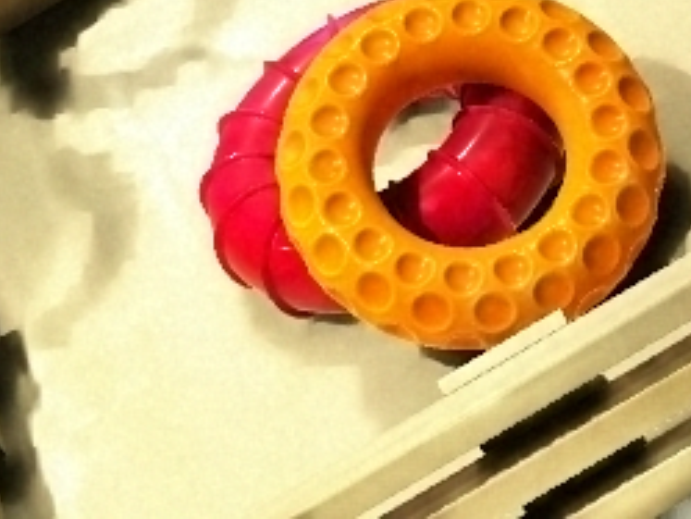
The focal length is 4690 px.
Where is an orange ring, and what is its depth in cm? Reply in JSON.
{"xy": [395, 270], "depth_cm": 105.8}
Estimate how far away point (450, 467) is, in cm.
105.7
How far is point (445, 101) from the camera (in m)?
1.150
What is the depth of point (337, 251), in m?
1.064
